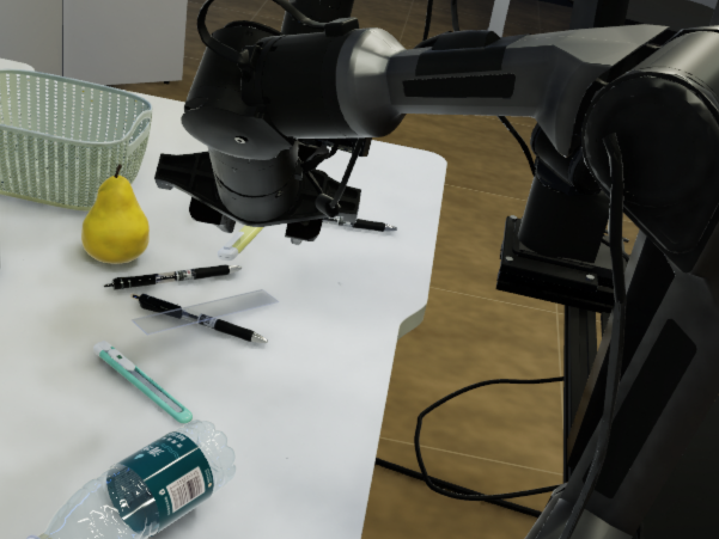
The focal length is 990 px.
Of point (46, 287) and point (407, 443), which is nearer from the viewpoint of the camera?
point (46, 287)

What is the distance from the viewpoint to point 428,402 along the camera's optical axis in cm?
212.3

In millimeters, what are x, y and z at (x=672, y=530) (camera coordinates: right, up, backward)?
(271, -225, -850)

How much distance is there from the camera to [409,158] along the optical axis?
1385mm

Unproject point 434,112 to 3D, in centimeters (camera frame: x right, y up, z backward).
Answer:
(3.8, 7.9, -49.6)

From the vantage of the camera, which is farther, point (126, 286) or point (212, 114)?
point (126, 286)

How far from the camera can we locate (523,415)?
213.2 cm

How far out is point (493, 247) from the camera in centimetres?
273.3

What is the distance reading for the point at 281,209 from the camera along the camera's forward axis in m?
0.69

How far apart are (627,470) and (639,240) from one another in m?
0.33

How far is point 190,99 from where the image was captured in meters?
0.55

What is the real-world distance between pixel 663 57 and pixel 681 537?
55.3 centimetres

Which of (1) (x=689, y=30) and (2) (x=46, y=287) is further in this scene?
(2) (x=46, y=287)

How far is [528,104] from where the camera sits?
454 mm

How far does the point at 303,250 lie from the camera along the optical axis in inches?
44.65

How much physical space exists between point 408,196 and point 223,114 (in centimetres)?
76.1

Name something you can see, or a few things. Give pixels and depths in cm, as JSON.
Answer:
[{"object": "yellow pear", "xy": [117, 218], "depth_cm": 102.3}, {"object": "green basket", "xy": [14, 163], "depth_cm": 109.7}, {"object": "clear water bottle", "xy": [72, 537], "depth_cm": 68.6}]

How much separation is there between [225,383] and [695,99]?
0.61 metres
